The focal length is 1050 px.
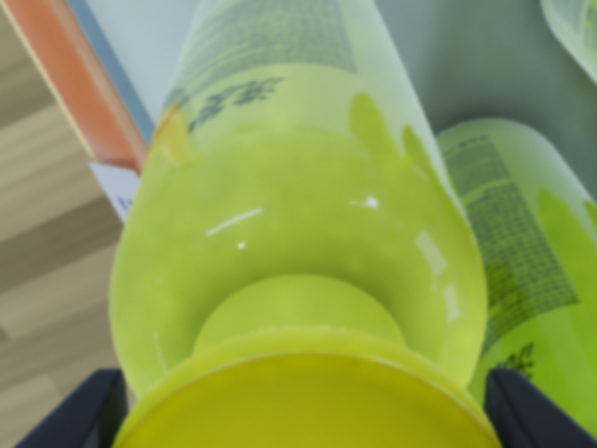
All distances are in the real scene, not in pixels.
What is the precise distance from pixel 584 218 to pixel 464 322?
12.5 cm

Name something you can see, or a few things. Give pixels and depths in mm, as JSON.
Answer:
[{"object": "yellow-green bottle", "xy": [344, 173], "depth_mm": 125}]

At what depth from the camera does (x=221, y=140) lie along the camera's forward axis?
5.22 inches

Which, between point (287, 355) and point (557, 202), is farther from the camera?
point (557, 202)

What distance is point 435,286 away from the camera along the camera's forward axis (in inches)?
4.99

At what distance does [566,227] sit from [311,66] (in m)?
0.102

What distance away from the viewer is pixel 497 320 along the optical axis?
21.5 centimetres

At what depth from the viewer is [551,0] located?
0.911 ft

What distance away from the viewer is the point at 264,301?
11.6 cm

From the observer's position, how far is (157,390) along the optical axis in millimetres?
96

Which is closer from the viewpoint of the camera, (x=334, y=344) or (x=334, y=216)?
(x=334, y=344)

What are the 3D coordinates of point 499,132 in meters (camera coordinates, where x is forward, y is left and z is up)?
(0.295, -0.056, 0.025)

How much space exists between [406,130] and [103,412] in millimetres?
64

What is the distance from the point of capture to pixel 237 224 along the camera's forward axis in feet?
0.404

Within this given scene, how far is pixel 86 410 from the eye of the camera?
9.9 cm

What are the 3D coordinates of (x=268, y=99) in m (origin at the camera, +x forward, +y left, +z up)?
(0.143, 0.004, 0.017)

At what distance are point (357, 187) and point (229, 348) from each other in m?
0.036

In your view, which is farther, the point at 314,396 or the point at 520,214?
the point at 520,214
